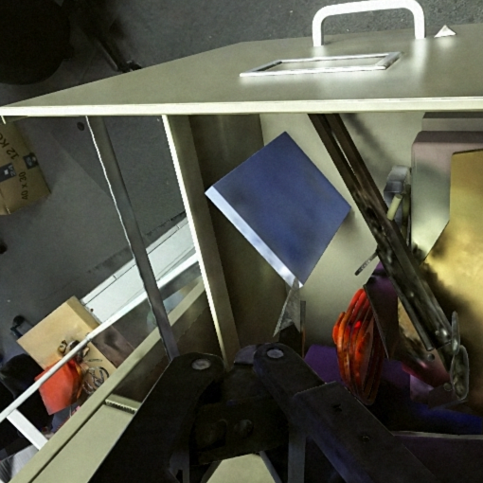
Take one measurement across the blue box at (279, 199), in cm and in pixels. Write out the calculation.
Actual span ~ 12.5 cm
Opposite edges: (244, 161), (325, 249)
Span in the image = sqrt((325 - 244)**2 + (249 - 161)**2) = 120 px
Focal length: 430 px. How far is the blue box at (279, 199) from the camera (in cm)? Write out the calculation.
Distance from the camera = focal length * actual span / span in the image = 430 * 12.5 / 120 = 44.8 cm
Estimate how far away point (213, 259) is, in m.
0.45
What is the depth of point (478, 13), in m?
1.27
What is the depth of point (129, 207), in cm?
33.2
